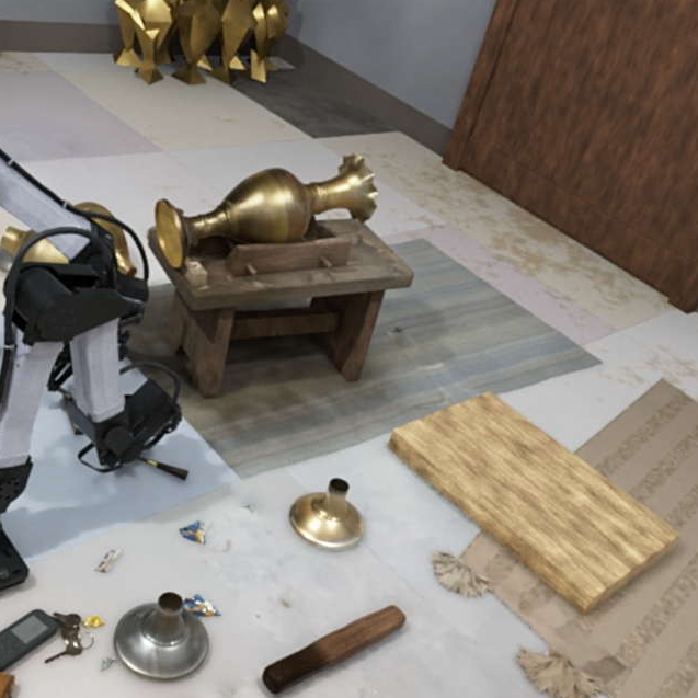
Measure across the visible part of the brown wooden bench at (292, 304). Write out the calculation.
Physical span: about 41.3 cm
Edge pixels: (169, 315), (383, 296)
Apparent span = sqrt((383 - 169)^2 + (315 - 296)^2) = 215 px
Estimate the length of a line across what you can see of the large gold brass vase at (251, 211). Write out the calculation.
Physical span: about 40.1 cm
Edge pixels: (156, 231), (375, 186)
Apparent span = sqrt((375 - 156)^2 + (231 - 186)^2) = 224 px
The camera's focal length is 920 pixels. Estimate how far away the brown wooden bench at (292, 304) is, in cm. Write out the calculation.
Depth = focal length * physical span / apparent span = 920 * 41.3 / 215 = 176.7 cm
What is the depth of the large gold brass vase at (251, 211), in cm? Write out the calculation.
Depth = focal length * physical span / apparent span = 920 * 40.1 / 224 = 164.7 cm
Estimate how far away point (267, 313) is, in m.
1.786
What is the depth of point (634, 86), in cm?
256.9
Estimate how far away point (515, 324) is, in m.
2.263
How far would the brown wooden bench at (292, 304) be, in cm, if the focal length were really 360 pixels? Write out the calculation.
Depth = focal length * physical span / apparent span = 360 * 41.3 / 215 = 69.2 cm
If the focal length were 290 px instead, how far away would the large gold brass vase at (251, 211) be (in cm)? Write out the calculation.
Depth = focal length * physical span / apparent span = 290 * 40.1 / 224 = 51.9 cm
